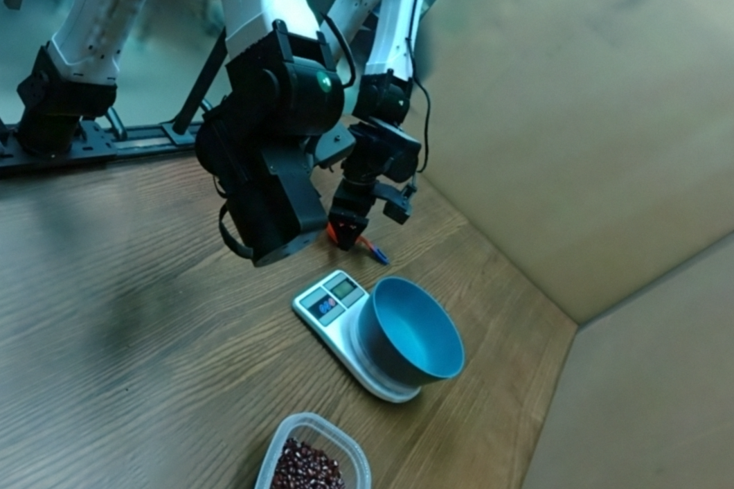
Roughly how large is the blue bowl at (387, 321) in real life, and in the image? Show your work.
True size ≈ 16.2 cm
Opposite edges: (368, 296), (449, 377)
Size in the image = √((449 − 368)² + (377 − 296)²) = 115 px
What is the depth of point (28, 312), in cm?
54.7
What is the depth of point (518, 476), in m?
0.81
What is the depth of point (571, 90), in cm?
118.0
